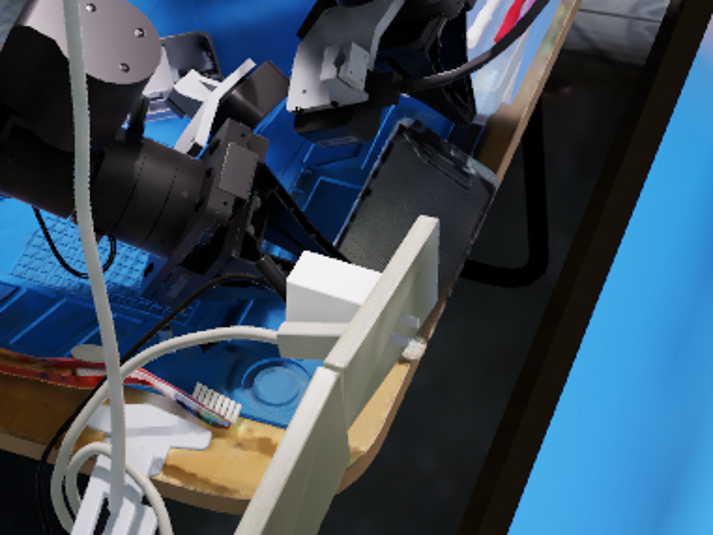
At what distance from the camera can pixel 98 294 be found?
0.71 m

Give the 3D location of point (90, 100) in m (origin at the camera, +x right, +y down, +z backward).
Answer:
(-0.127, -0.080, -0.760)

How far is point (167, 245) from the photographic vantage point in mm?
840

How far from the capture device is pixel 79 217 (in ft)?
2.17

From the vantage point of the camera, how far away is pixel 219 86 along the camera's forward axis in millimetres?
871

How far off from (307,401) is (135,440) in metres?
0.17

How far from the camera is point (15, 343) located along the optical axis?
0.90m

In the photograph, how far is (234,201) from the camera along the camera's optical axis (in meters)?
0.84

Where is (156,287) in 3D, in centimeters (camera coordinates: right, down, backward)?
(-10.8, 1.1, -86.6)

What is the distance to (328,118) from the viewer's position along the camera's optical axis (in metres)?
0.86

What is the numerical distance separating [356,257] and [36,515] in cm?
56.3

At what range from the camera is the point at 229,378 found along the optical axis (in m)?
0.87
